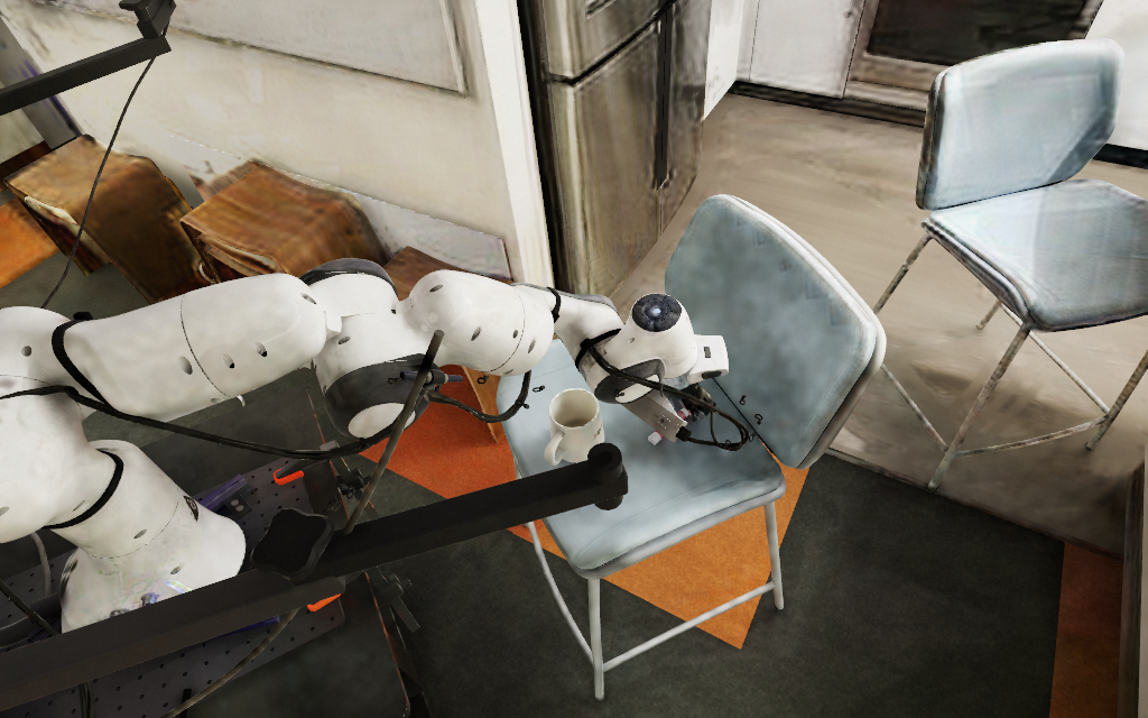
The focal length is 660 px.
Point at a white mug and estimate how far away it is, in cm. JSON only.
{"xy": [577, 429], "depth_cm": 109.9}
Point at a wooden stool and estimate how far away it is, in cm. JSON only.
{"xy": [276, 212], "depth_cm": 194.2}
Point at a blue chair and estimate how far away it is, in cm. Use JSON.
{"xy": [1040, 270], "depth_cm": 140.1}
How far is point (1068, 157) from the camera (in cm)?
156.8
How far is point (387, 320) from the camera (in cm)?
69.6
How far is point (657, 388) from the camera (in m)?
0.890
